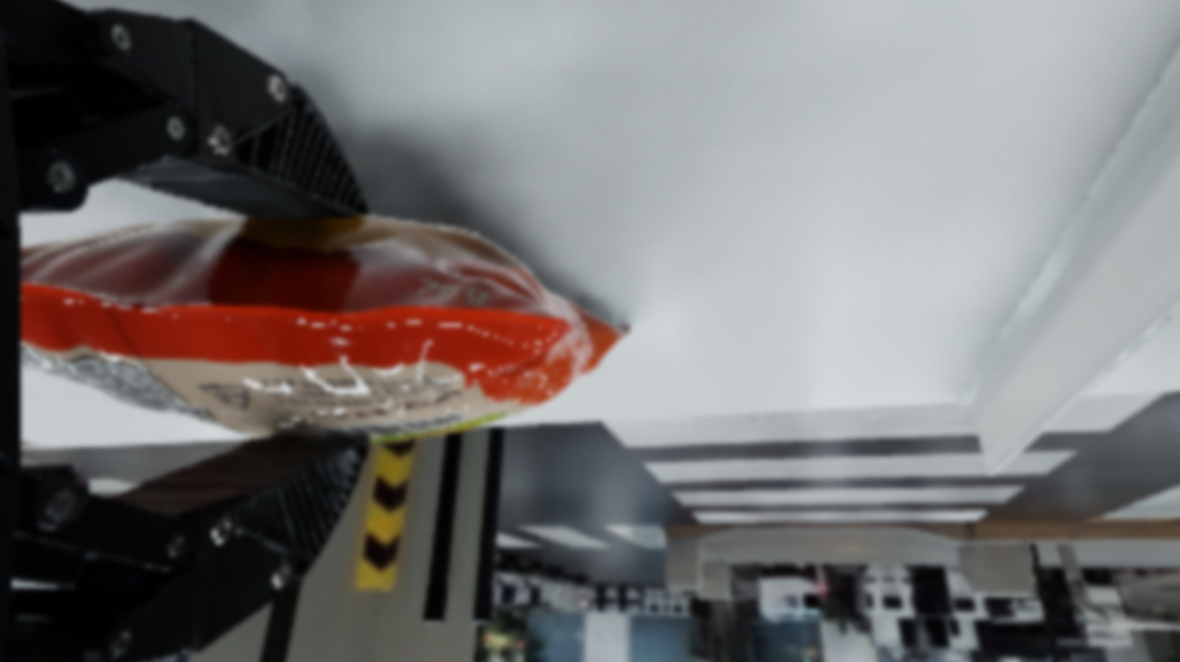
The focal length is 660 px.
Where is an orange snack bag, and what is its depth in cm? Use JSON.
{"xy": [172, 342], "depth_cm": 13.7}
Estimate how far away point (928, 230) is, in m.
0.238
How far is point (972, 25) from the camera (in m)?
0.158
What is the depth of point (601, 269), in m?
0.272
